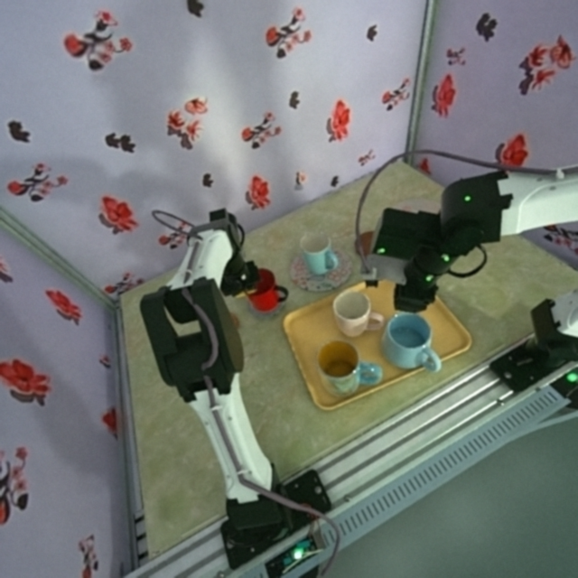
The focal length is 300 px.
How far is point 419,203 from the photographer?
95.4 centimetres

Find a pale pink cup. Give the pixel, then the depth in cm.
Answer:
(349,303), 71.9 cm

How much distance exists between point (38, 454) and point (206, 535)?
0.337 metres

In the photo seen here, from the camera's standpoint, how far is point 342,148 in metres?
0.995

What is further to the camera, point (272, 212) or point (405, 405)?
point (272, 212)

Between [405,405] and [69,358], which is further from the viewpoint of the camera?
[69,358]

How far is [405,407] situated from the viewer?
61.8 centimetres

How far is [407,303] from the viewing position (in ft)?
1.770

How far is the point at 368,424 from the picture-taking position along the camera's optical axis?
61.0 cm

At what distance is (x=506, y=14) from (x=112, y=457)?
1.350m

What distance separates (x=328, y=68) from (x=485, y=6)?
0.373 meters

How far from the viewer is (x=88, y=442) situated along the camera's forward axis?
65.7 centimetres

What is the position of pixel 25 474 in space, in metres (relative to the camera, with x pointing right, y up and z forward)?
(-0.438, -0.309, 0.496)

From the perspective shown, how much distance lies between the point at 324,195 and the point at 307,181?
105mm

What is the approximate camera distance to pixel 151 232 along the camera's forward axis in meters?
0.906

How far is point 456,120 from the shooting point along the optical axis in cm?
88.9

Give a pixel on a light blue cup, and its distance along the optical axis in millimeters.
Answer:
(321, 255), 782 millimeters

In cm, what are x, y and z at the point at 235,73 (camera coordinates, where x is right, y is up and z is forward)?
(-13.0, 52.1, 72.2)

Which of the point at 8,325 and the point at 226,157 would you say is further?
the point at 226,157
